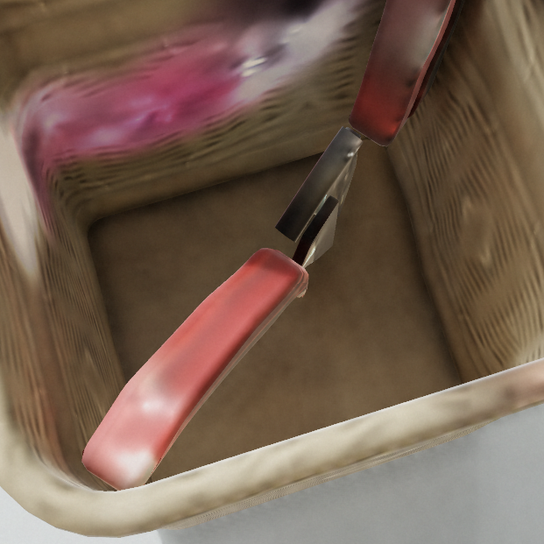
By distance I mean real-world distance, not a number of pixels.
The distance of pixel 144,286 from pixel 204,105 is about 7 centimeters.
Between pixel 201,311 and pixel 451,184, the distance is 10 centimeters.
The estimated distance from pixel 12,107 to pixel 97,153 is 5 centimeters.
